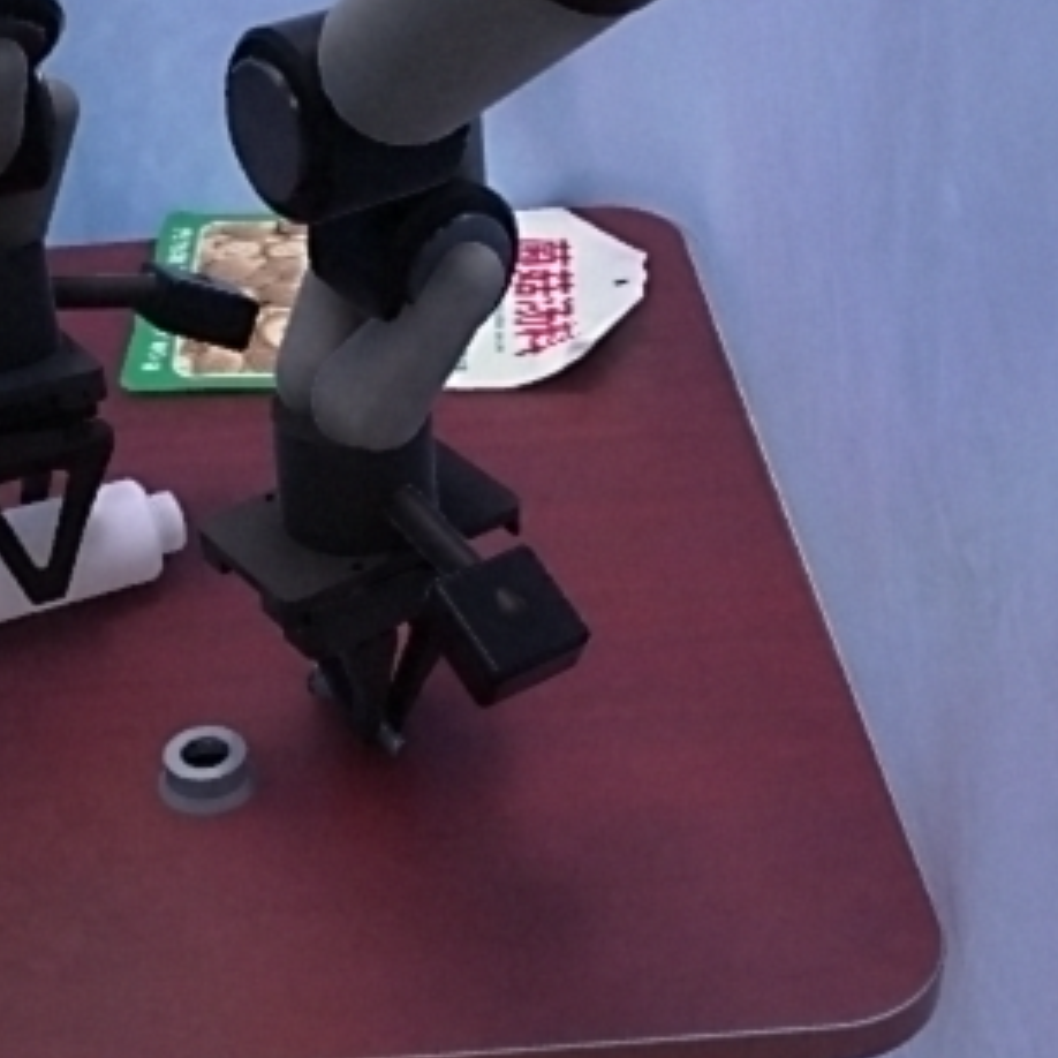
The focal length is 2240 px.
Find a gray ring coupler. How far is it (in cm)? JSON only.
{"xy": [233, 786], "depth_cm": 82.9}
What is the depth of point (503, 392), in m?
1.066
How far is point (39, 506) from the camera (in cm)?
92.4
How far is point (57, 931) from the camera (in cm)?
78.3
